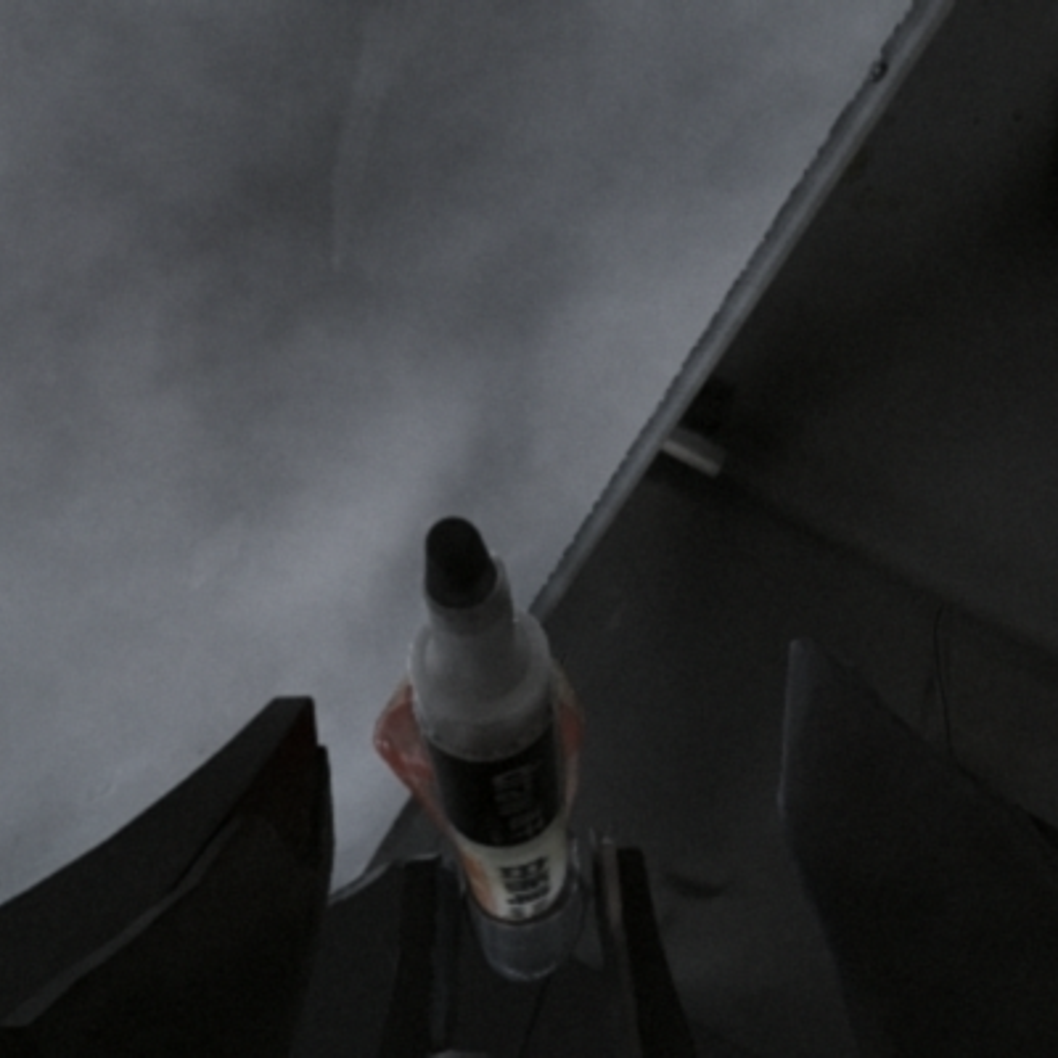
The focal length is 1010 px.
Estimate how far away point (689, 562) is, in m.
1.302
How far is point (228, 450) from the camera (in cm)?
20.6
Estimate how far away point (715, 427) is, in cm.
109.0
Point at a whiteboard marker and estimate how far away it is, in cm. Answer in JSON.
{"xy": [503, 818], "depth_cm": 11.2}
